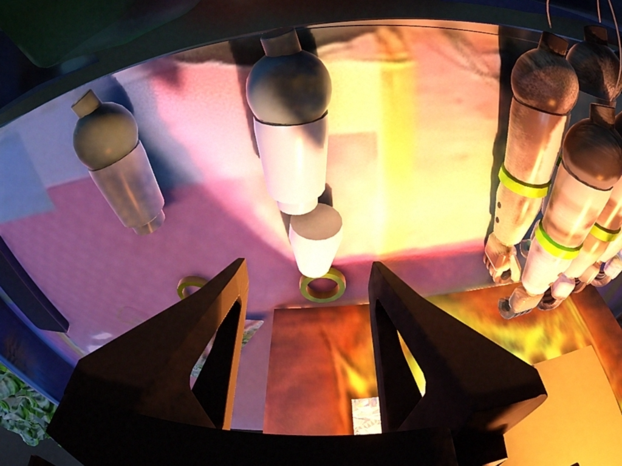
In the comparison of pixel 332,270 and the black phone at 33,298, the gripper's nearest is pixel 332,270.
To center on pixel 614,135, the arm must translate right.
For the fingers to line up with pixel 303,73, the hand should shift 2 millimetres to the left.
